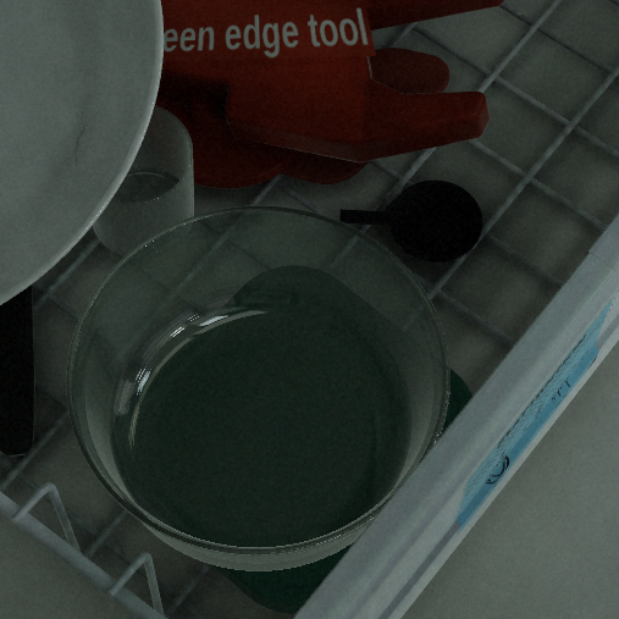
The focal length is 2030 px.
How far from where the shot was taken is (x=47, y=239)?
84.0cm

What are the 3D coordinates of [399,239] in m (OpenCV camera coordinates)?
(0.040, -0.031, 0.891)

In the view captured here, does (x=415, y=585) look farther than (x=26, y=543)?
No

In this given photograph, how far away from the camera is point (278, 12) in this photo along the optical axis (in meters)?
0.904

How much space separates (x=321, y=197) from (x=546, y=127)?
0.362ft

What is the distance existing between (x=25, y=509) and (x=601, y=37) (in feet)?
1.242

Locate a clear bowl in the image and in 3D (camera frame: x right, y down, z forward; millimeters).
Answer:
(186,386), at (-52, 32, 855)

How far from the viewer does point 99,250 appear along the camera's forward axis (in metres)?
0.907

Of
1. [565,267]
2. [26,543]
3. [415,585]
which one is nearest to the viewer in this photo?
[415,585]

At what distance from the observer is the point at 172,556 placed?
84.5cm

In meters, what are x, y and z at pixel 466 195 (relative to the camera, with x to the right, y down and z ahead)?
(0.070, -0.050, 0.900)

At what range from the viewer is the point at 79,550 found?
2.707 feet

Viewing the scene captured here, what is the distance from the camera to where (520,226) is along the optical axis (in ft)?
2.997

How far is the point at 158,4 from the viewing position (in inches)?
33.77

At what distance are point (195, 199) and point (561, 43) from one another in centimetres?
18.9

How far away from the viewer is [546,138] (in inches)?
36.75

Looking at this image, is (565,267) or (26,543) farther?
(565,267)

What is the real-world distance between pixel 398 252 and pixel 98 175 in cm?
14.6
